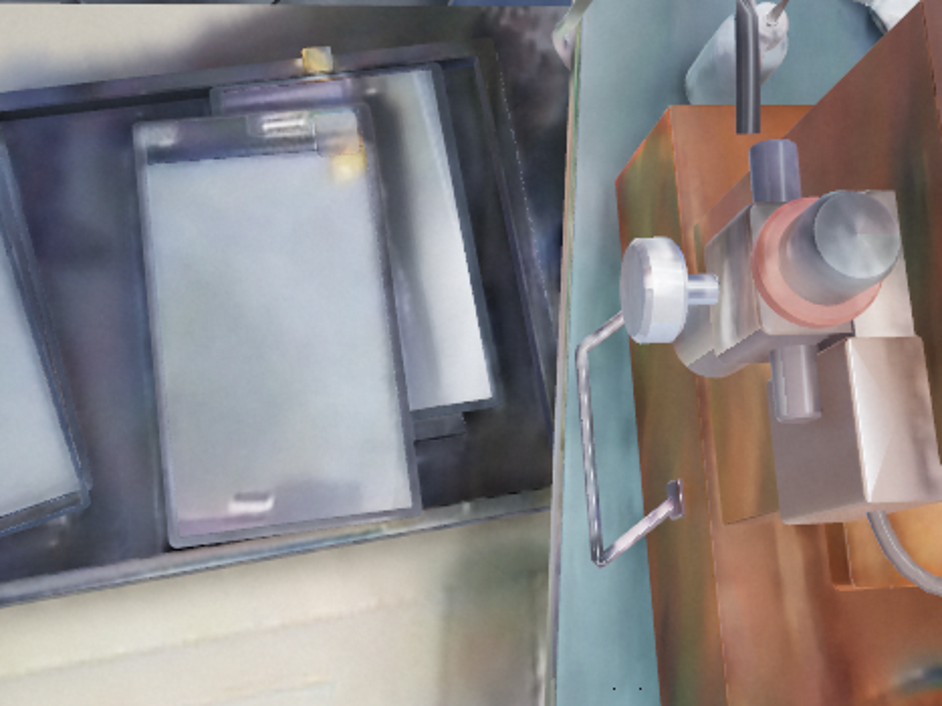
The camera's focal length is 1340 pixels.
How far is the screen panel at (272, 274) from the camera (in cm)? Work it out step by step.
True size ≈ 27.2 cm
Endpoints: (258, 113), (295, 532)
Size in pixels = √((295 − 258)² + (532 − 113)²) = 421 px
Distance = focal length × true size ÷ size in pixels = 1340 × 27.2 ÷ 421 = 86.6 cm
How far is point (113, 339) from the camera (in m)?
0.850
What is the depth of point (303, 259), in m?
0.860
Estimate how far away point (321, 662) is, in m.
0.843
